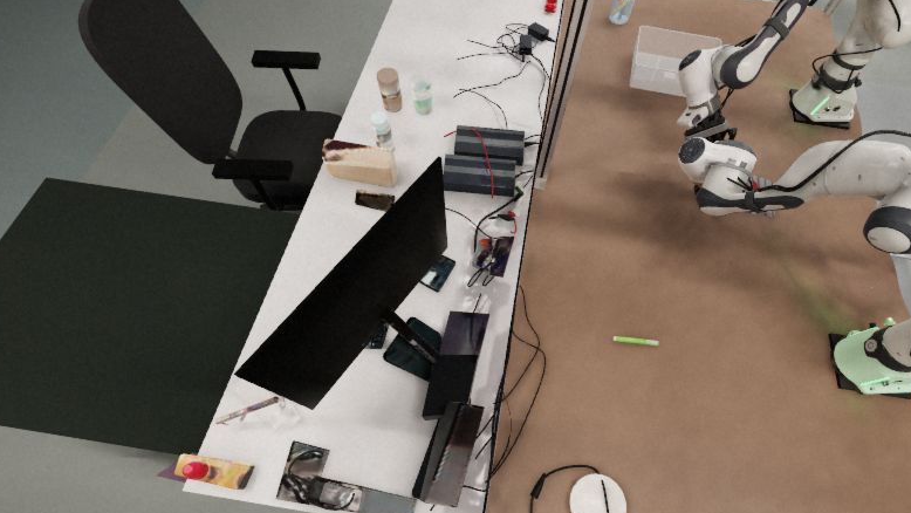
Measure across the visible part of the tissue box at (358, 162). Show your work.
True size ≈ 23.6 cm
Edge pixels: (322, 157), (396, 169)
Size in pixels = √((396 − 322)² + (169 − 157)²) = 75 px
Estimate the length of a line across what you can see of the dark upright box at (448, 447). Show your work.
True size ≈ 22.5 cm
Edge pixels: (432, 504), (461, 403)
Size in pixels = √((461 − 432)² + (504 − 403)²) = 105 px
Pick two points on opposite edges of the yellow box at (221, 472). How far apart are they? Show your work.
True size ≈ 17.9 cm
Edge pixels: (175, 466), (250, 477)
Size in pixels = √((250 − 175)² + (477 − 466)²) = 76 px
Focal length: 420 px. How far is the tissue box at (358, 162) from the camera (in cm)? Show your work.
Distance = focal length × true size / size in pixels = 420 × 23.6 / 75 = 132.2 cm
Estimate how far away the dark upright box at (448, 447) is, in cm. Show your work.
Distance = focal length × true size / size in pixels = 420 × 22.5 / 105 = 90.0 cm
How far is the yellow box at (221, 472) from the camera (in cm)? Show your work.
Distance = focal length × true size / size in pixels = 420 × 17.9 / 76 = 98.9 cm
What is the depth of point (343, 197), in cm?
141.1
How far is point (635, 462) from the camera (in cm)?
110.0
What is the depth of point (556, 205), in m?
1.424
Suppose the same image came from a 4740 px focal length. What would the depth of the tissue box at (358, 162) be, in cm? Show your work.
Distance = focal length × true size / size in pixels = 4740 × 23.6 / 75 = 1491.5 cm
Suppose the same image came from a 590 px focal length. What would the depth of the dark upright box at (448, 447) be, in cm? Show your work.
Distance = focal length × true size / size in pixels = 590 × 22.5 / 105 = 126.4 cm
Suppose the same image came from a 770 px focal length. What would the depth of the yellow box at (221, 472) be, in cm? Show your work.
Distance = focal length × true size / size in pixels = 770 × 17.9 / 76 = 181.4 cm
